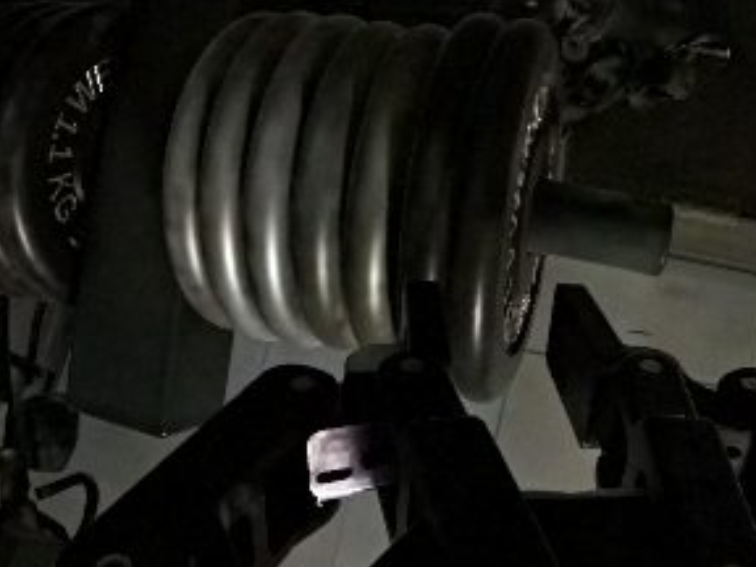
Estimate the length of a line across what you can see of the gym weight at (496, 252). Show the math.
Actual size ≈ 11.9 cm
Endpoints: (476, 403), (529, 18)
Size in the image = √((529 − 476)² + (403 − 18)²) = 389 px
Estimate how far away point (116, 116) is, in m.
0.266
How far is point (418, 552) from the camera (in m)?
0.088
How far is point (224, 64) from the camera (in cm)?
21.9
